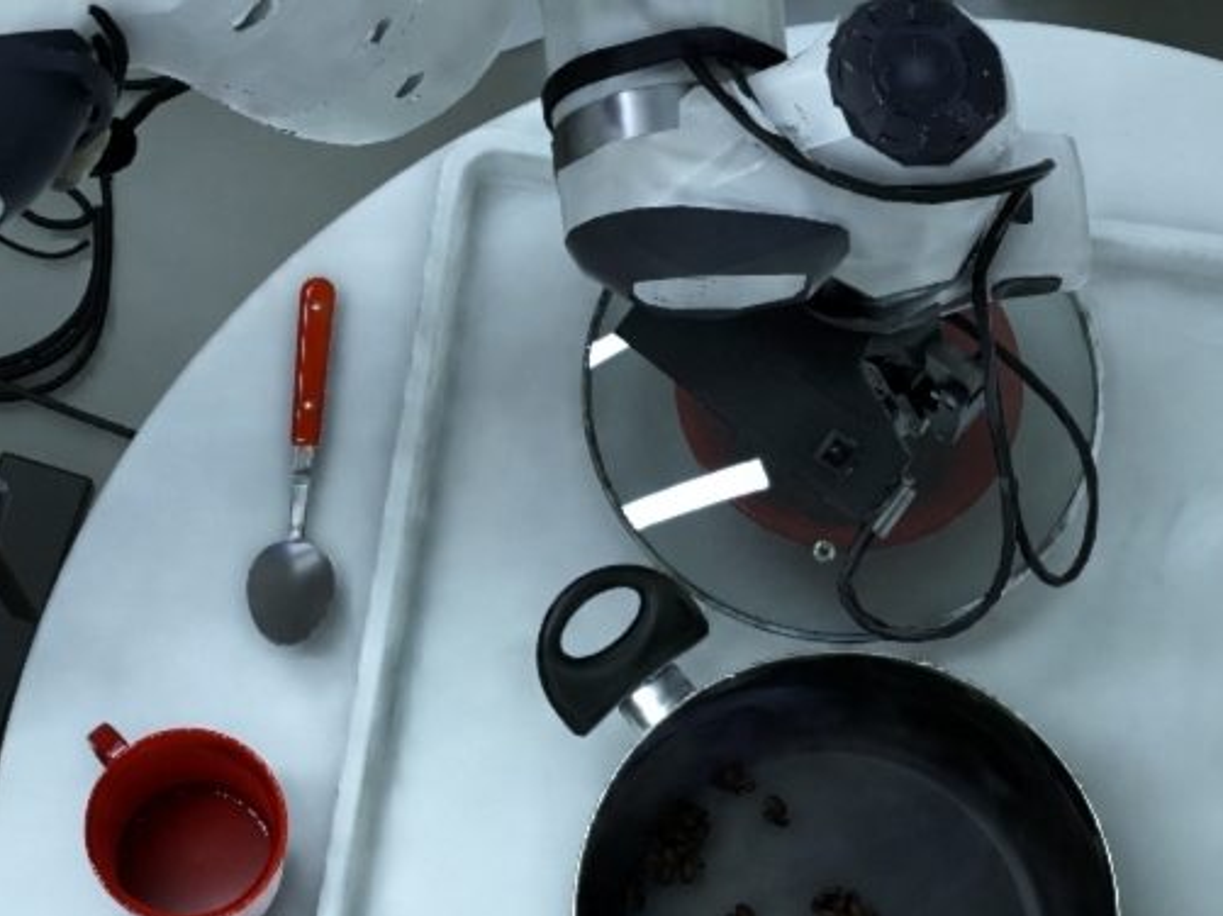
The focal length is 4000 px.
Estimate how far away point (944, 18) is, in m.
1.508
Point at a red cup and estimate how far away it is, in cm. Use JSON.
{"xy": [208, 829], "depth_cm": 187.5}
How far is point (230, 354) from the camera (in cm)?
193.3
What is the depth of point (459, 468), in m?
1.916
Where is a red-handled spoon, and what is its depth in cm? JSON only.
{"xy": [276, 573], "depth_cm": 190.1}
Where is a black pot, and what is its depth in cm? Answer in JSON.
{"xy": [968, 834], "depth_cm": 187.5}
